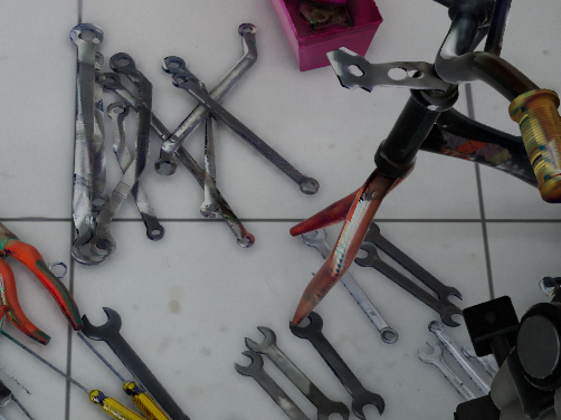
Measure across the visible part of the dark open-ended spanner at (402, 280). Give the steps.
True span ~ 10.3 cm
Edge pixels: (367, 256), (452, 314)
Span in pixels = sqrt((452 - 367)**2 + (314 - 256)**2) = 103 px
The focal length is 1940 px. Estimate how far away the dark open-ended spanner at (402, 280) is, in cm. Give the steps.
Distance = focal length * true span / span in pixels = 1940 * 10.3 / 103 = 194.0 cm
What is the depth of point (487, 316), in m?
1.60
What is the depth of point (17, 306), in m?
1.90
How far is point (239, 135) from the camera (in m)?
2.03
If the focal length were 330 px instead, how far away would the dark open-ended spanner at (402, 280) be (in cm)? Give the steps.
Distance = focal length * true span / span in pixels = 330 * 10.3 / 103 = 33.0 cm
